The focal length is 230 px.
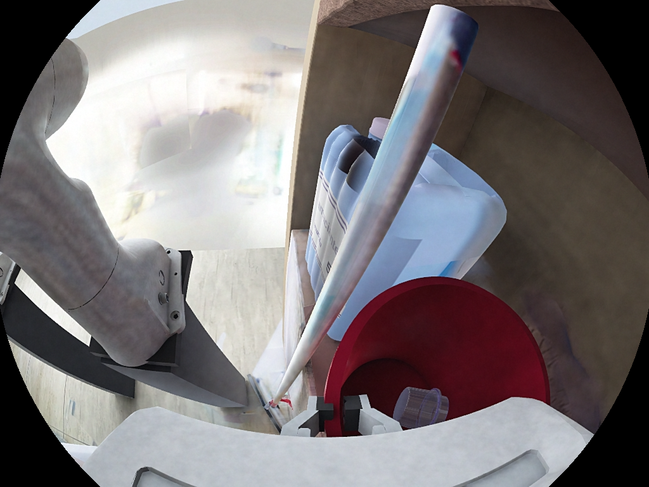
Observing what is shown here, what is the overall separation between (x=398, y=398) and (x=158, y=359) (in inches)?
13.03

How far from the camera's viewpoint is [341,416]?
8.98 inches

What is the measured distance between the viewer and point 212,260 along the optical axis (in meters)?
1.335

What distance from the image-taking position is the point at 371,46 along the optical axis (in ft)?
0.751

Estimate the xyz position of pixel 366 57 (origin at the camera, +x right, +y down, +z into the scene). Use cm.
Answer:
(5.9, -26.0, 24.1)

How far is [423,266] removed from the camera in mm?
191

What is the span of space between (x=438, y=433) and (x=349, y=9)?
27.1cm

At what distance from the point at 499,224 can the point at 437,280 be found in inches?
3.57

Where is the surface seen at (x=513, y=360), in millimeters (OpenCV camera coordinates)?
(191, 118, 153)

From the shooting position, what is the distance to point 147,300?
0.678 ft

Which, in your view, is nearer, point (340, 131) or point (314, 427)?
point (314, 427)

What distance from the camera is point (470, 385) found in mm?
199

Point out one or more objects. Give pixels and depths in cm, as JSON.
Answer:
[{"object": "broom handle", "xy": [434, 82], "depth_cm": 6.3}]

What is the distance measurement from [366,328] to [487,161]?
0.379 meters

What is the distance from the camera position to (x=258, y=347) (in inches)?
40.44

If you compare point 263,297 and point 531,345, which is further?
point 263,297

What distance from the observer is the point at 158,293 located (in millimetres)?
251
